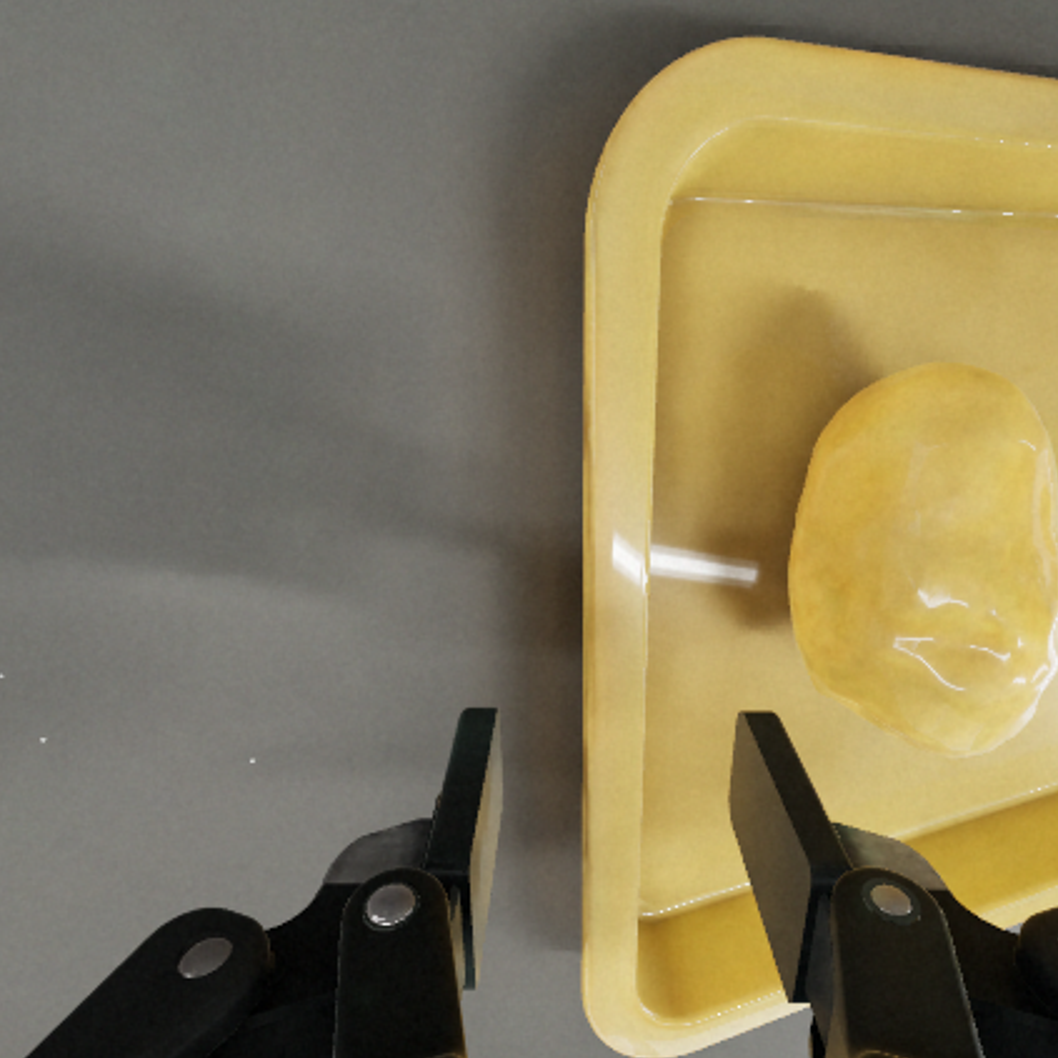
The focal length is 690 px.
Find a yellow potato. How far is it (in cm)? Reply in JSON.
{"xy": [961, 544], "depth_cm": 14.1}
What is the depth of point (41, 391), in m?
0.13
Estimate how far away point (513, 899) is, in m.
0.21
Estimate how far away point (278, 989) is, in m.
0.07
